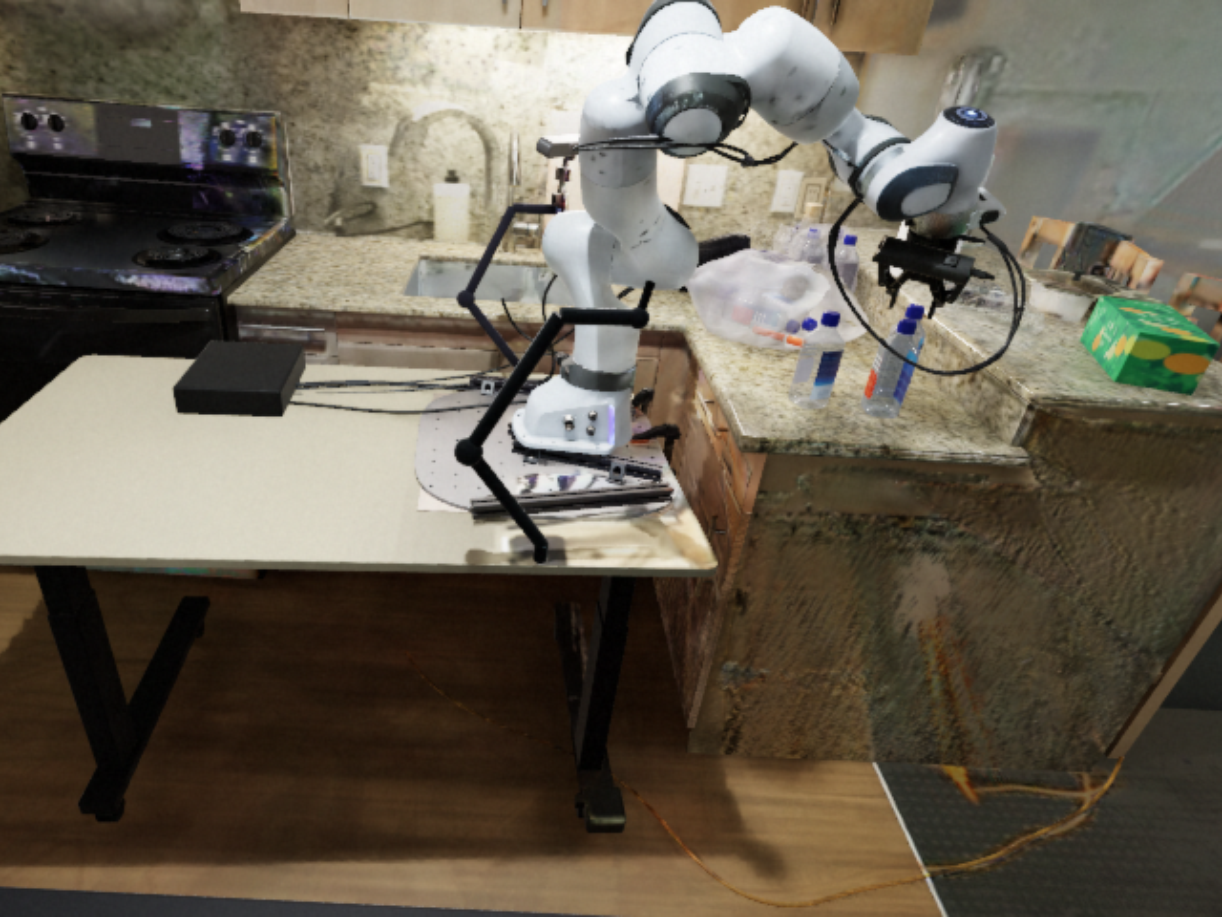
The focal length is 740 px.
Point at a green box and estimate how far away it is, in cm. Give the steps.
Position in the image: (1114, 329)
Edge pixels: (1082, 333), (1213, 356)
Apparent span = sqrt((1213 - 1082)^2 + (356 - 333)^2) = 133 px
True span ≈ 23.8 cm
Distance = focal length * true span / apparent span = 740 * 23.8 / 133 = 132.4 cm
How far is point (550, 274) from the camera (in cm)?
219.9
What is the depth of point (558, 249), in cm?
119.9
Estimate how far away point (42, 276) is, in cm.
168.2
